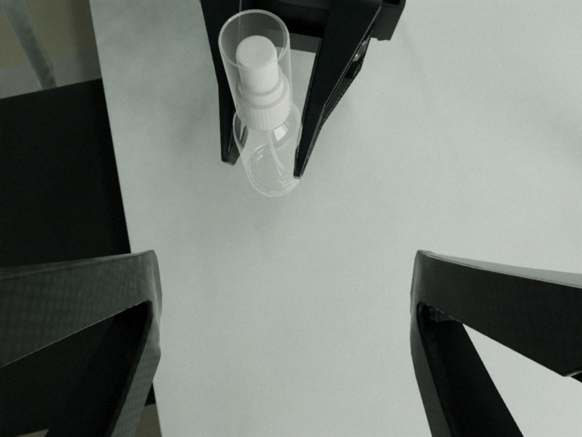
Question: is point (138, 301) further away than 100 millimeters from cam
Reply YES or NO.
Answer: NO

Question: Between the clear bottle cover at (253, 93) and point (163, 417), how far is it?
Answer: 191 millimeters

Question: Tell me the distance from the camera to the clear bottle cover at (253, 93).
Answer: 139 millimeters

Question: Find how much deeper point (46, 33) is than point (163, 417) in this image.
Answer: 937 millimeters

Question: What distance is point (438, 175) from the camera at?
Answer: 264 millimeters

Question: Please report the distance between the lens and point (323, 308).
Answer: 244 millimeters

